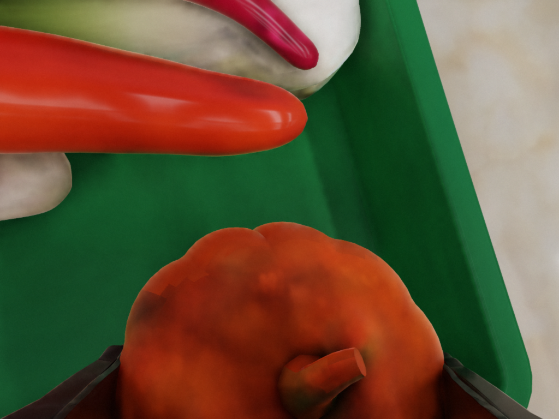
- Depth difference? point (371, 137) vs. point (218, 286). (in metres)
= 0.112
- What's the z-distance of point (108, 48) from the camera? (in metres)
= 0.157
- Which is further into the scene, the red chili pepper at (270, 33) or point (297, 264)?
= red chili pepper at (270, 33)
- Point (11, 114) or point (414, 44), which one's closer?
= point (11, 114)
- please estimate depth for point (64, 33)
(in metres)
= 0.180
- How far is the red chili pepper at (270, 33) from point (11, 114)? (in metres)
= 0.080
